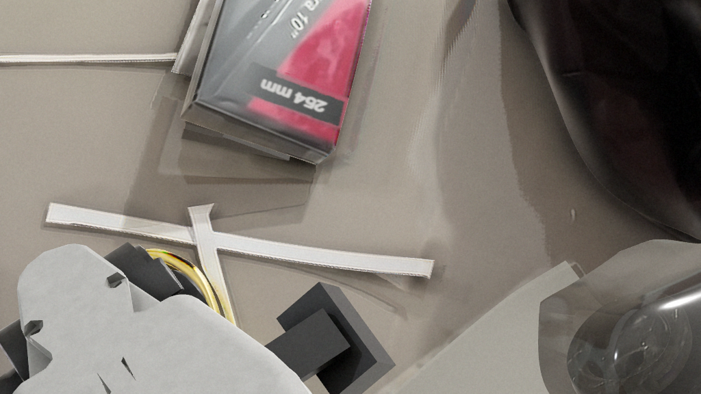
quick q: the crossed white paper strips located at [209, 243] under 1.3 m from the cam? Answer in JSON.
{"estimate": true}

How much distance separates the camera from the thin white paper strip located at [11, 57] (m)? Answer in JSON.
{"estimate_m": 1.034}

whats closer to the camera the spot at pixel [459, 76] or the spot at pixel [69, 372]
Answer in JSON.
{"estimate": "spot at pixel [69, 372]"}

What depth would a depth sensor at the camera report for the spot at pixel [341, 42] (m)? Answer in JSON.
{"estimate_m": 1.040}

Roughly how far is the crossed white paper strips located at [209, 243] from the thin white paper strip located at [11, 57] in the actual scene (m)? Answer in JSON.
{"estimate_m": 0.158}

